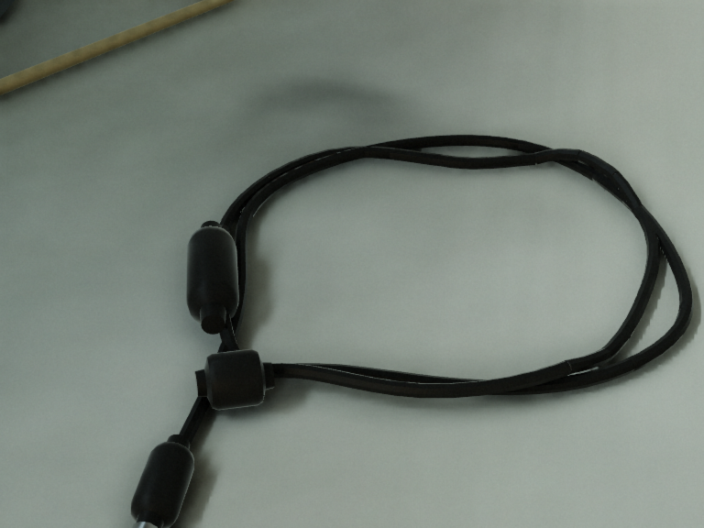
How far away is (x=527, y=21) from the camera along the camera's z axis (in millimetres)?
560

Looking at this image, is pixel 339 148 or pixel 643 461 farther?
pixel 339 148

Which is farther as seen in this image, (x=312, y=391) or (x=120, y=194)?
(x=120, y=194)

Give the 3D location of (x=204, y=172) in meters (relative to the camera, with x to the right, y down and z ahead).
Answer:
(-0.046, -0.029, 0.466)

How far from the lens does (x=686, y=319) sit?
0.395m

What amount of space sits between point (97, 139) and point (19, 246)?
0.065m

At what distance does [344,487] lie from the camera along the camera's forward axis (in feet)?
1.136

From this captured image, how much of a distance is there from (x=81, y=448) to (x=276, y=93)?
189 millimetres

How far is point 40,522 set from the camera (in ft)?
1.103

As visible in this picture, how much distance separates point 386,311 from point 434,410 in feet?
0.143

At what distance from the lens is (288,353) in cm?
38.9

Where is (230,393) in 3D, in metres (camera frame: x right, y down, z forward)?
(-0.029, 0.031, 0.361)

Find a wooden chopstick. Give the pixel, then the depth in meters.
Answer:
(84,51), 0.527 meters

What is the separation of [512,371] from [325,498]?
0.220 feet

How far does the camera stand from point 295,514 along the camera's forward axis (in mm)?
338

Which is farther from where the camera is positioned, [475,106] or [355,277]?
[475,106]

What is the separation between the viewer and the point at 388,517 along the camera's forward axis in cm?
33.8

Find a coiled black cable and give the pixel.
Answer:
(221, 273)

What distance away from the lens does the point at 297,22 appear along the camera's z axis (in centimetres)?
55.9
